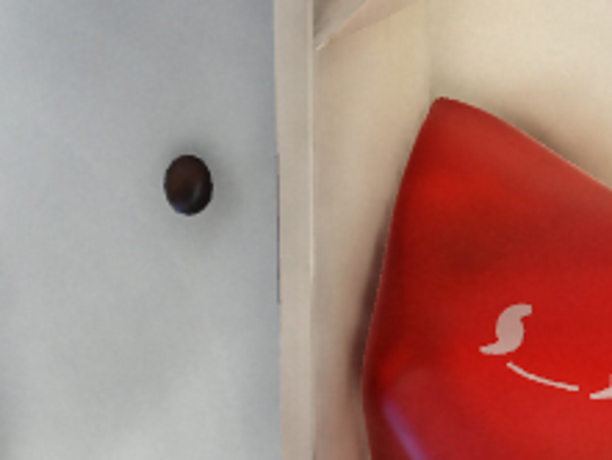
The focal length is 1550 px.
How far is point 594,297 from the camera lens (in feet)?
0.641

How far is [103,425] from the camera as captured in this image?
0.278m

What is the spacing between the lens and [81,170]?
26.5 cm

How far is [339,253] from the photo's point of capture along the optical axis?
198 millimetres

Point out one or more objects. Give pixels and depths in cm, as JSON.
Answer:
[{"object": "red faceted toy", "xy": [480, 356], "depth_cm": 19.5}, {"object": "coffee bean", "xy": [186, 200], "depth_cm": 25.5}]

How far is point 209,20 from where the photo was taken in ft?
0.823

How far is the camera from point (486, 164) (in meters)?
0.219

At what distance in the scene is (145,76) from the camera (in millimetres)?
257

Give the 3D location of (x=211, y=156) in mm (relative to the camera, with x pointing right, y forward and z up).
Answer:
(-15, 257, 12)

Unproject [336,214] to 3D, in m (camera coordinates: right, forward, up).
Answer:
(0.004, 0.195, 0.002)

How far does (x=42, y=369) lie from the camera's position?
0.278 meters
